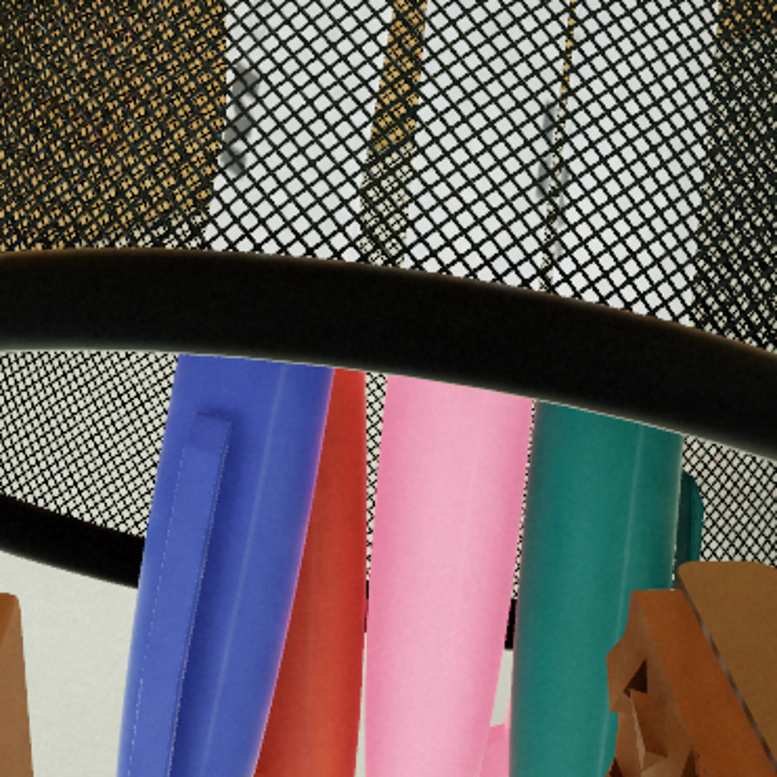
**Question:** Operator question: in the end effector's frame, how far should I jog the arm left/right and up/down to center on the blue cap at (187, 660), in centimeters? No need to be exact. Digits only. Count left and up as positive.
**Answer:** [+1, -3]

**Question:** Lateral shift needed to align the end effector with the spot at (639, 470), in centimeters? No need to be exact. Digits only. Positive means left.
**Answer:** -3

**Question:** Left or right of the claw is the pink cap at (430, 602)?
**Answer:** right

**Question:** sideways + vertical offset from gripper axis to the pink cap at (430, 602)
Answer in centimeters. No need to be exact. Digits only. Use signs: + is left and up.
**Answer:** [-1, -3]

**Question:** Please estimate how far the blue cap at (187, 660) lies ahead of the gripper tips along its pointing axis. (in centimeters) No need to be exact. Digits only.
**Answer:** 5

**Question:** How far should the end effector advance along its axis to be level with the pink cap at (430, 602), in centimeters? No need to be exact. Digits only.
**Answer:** 6

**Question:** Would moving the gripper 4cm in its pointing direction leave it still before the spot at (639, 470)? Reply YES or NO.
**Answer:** YES

